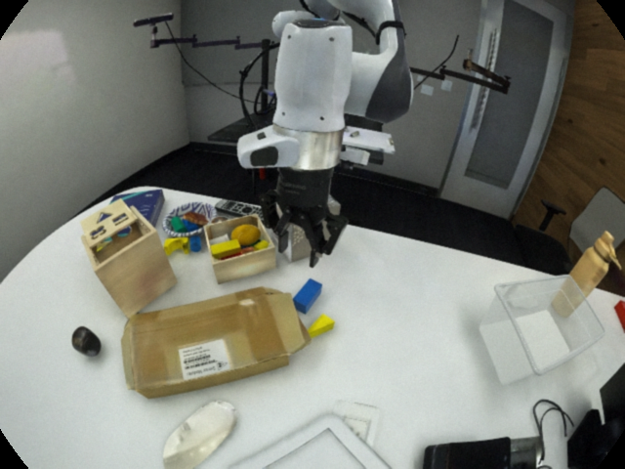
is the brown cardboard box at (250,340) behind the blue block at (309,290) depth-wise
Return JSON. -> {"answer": false}
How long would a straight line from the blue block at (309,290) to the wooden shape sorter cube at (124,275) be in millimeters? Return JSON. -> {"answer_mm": 348}
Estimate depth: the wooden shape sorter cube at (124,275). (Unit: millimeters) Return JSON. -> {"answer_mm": 363}
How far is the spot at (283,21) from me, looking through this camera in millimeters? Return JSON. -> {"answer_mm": 590}
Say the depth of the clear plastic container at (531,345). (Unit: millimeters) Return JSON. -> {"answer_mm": 389}
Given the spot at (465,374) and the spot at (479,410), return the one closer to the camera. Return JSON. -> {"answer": "spot at (479,410)"}
